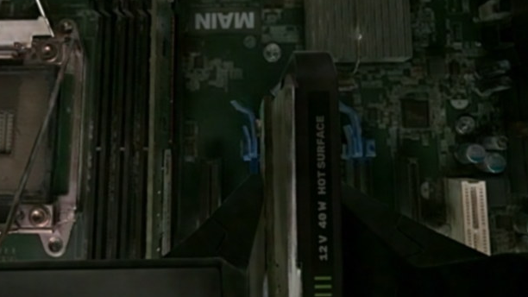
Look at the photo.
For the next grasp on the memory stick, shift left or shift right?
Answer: Left
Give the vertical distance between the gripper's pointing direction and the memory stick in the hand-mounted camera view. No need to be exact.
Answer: Down 3cm
